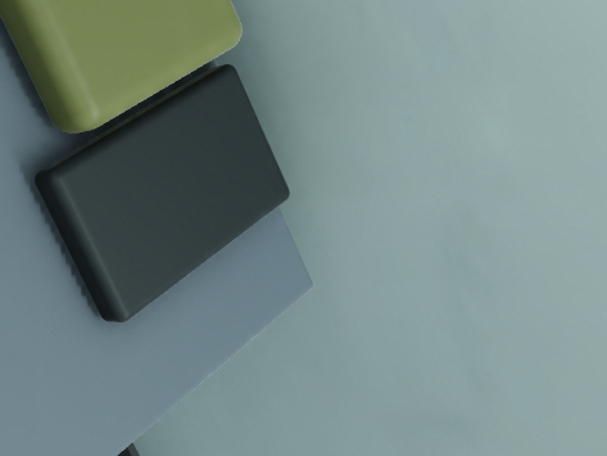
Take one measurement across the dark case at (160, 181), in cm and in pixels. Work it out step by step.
Physical size ≈ 12.0 cm
Opposite edges: (124, 119), (207, 259)
Apparent size = sqrt((207 - 124)^2 + (259 - 119)^2) = 163 px
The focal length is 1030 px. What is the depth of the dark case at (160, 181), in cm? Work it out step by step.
Distance from the camera = focal length * physical size / apparent size = 1030 * 12.0 / 163 = 75.8 cm
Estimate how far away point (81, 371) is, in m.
0.717
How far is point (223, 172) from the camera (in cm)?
77.5
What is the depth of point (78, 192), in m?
0.695
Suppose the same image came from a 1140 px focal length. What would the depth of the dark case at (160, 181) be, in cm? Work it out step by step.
Distance from the camera = focal length * physical size / apparent size = 1140 * 12.0 / 163 = 83.9 cm
